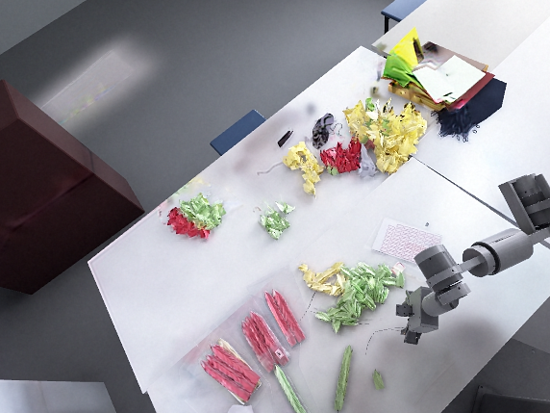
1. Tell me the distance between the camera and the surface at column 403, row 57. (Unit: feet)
4.4
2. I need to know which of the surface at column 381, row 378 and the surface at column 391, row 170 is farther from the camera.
surface at column 391, row 170
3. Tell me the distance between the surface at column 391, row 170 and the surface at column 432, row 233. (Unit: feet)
0.9
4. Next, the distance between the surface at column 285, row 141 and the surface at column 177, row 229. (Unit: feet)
1.9
